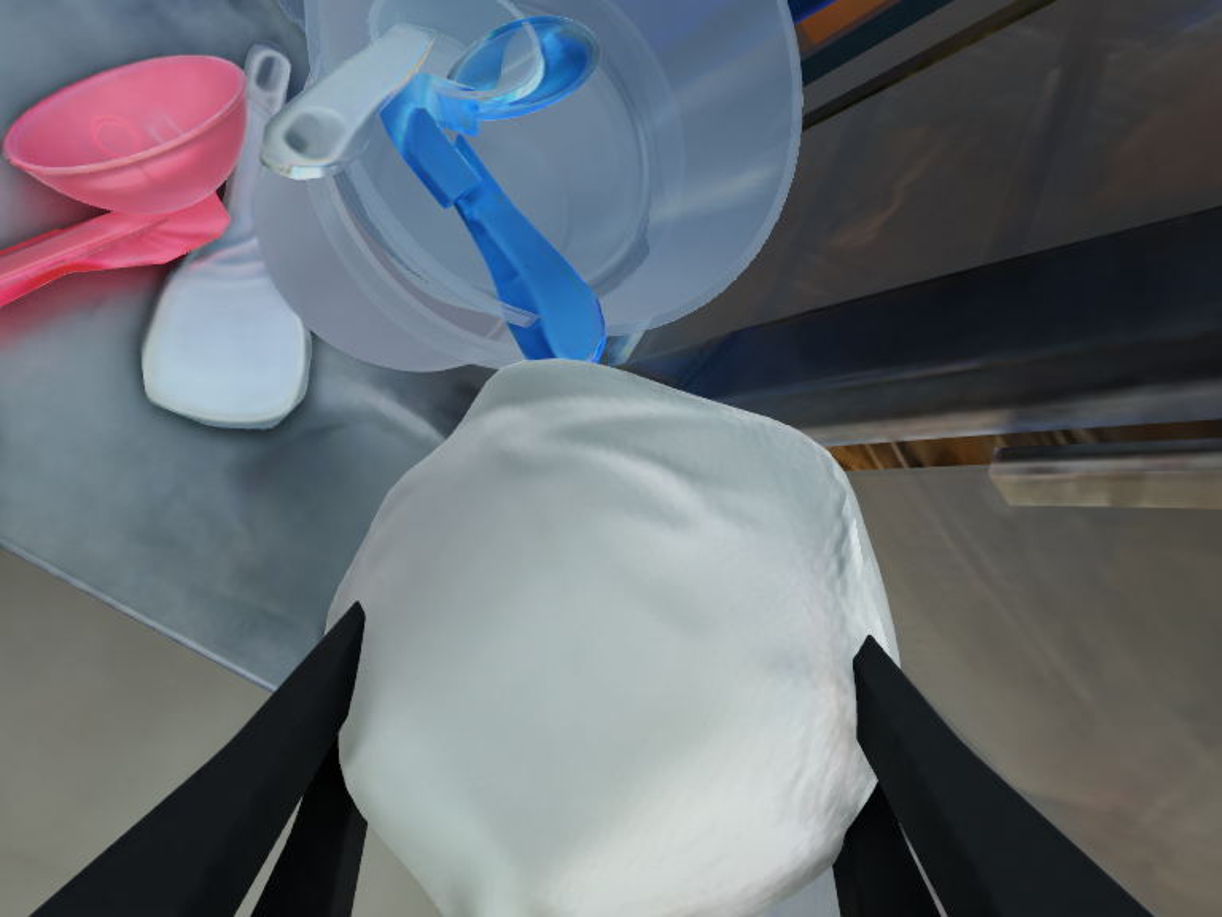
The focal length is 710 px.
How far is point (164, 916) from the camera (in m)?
0.07
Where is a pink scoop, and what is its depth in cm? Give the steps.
Location: (75, 139)
Endpoints: (91, 74), (142, 265)
Size in the image = √((142 − 91)² + (265 − 74)²) = 198 px
Actual size ≈ 9.4 cm
Depth = focal length × actual size / size in the image = 710 × 9.4 / 198 = 33.7 cm
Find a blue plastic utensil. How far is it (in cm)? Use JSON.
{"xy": [575, 59], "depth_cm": 28.8}
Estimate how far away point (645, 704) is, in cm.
9.1
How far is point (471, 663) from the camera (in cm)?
9.6
